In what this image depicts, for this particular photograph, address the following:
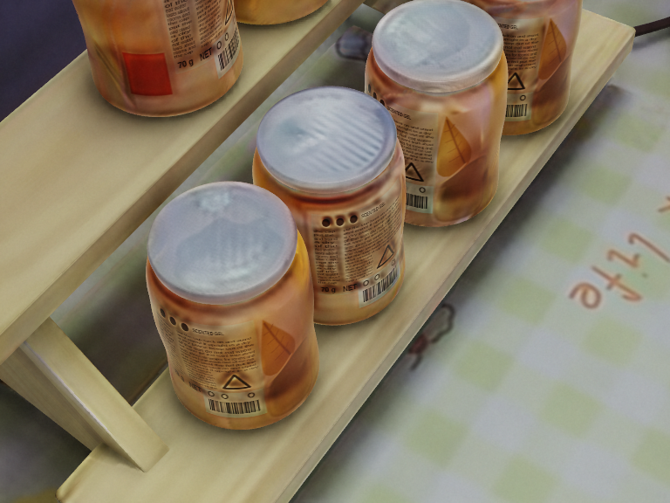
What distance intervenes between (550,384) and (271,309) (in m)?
0.174

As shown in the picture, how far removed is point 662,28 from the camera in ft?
2.237

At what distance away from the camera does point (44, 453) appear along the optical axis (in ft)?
1.731

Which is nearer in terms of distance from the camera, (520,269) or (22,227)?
(22,227)

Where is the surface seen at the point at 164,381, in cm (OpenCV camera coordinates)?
(-7.4, 5.6, 49.8)

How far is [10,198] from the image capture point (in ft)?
1.474

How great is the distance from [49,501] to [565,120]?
1.029ft

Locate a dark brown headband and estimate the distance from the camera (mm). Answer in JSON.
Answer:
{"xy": [659, 24], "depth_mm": 680}

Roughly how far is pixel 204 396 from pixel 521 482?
0.149 metres

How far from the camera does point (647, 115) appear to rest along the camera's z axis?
65.0cm

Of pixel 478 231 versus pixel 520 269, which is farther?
pixel 520 269

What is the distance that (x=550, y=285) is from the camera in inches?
22.70

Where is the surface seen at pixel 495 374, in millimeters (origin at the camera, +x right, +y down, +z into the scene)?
(77, 58, 545)

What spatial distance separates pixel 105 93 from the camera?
47.5 centimetres

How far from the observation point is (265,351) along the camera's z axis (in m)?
0.439

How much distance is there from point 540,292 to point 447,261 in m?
0.067

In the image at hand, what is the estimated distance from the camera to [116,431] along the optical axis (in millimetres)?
465

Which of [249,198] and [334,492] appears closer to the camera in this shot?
[249,198]
